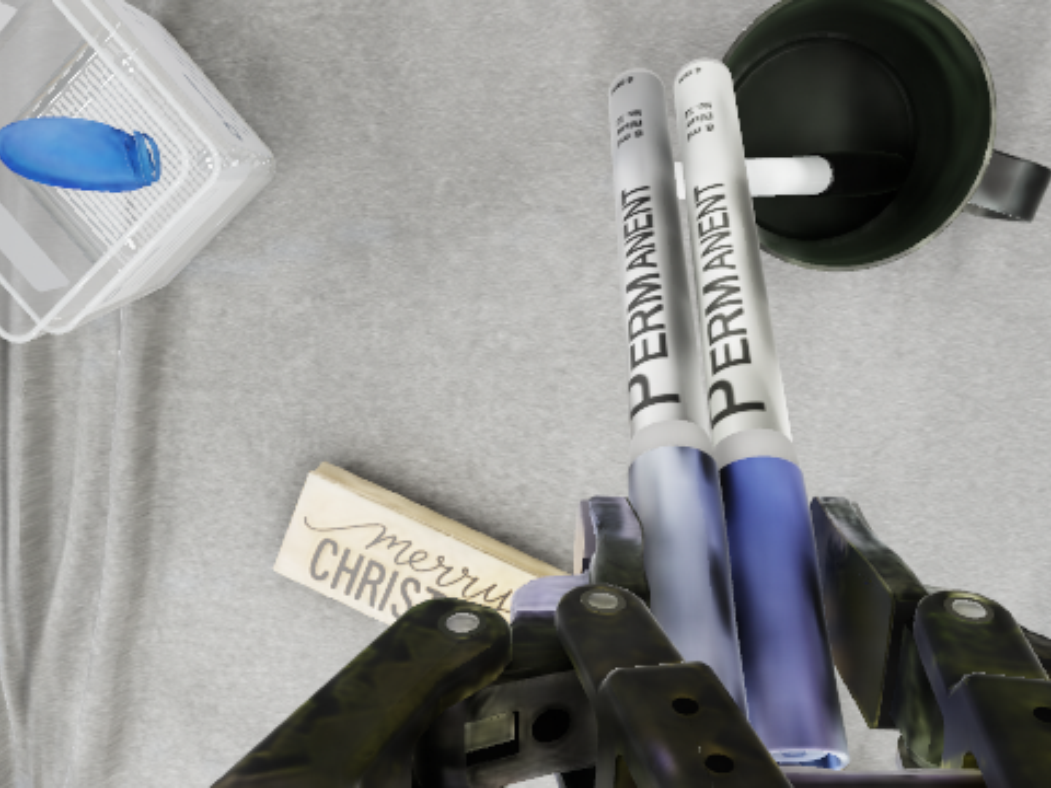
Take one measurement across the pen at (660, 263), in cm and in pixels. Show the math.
Real size ~ 1.4 cm
Edges: (619, 266), (687, 262)
Apparent size = sqrt((687 - 619)**2 + (266 - 262)**2) = 68 px
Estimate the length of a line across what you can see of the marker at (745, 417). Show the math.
Real size ~ 1.4 cm
Edges: (709, 423), (785, 411)
Apparent size = sqrt((785 - 709)**2 + (423 - 411)**2) = 77 px
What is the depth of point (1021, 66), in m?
0.36
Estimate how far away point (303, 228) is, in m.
0.43
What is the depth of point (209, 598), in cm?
47.4
